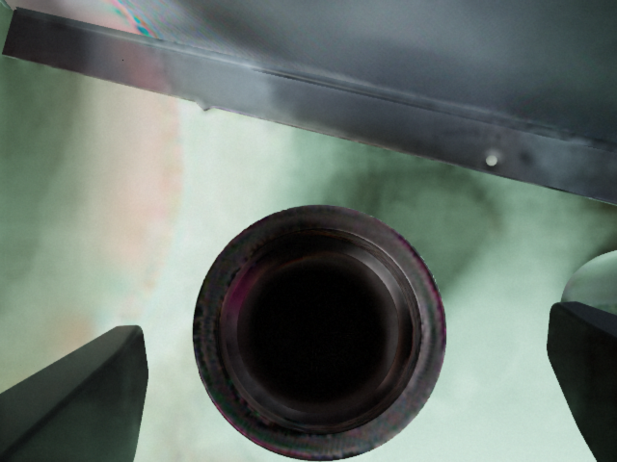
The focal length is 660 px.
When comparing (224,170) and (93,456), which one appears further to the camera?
(224,170)

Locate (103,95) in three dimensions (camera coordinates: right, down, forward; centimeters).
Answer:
(-7.4, -4.9, 24.0)

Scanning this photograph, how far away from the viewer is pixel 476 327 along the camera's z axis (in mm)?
228

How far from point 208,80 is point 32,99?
2.53 inches

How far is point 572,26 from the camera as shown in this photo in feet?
0.563

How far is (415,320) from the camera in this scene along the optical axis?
14.7cm

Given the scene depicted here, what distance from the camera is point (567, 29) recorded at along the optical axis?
0.173 m

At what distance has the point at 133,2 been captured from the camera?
0.708 feet

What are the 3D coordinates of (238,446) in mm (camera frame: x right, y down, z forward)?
(-23, 72, 221)

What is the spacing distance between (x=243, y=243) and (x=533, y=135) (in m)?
0.139

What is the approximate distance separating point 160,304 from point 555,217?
0.142 m

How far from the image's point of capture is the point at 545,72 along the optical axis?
19.8cm

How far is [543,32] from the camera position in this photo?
177mm

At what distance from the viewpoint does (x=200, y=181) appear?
23.5cm

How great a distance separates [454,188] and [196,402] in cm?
11.7

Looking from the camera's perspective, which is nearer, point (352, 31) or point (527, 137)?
point (352, 31)

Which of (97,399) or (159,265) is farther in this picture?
(159,265)
